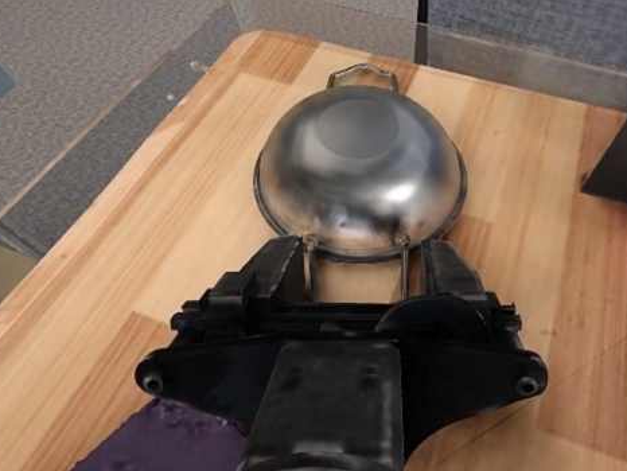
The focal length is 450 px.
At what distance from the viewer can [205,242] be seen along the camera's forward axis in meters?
0.199

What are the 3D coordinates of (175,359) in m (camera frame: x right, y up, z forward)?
(-0.032, -0.029, 0.119)

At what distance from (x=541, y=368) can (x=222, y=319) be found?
8.3 centimetres

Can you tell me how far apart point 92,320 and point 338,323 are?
106mm

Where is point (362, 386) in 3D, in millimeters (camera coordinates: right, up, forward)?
(11, -31, 95)

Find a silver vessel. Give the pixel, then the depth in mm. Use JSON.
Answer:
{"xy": [349, 172], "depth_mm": 170}

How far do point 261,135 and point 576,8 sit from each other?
0.554 ft

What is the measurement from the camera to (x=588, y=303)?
0.162 m

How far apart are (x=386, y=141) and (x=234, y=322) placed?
91mm

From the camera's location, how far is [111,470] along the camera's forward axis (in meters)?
0.153

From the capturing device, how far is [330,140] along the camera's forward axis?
178 millimetres

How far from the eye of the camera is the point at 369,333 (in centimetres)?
11.2

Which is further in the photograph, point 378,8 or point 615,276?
point 378,8

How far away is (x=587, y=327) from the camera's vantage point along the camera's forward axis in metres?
0.158

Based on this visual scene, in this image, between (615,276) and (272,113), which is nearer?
(615,276)

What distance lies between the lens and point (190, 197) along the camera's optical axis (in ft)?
0.694

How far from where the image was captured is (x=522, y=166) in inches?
7.73

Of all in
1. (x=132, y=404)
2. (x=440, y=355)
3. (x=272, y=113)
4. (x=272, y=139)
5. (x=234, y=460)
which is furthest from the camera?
(x=272, y=113)
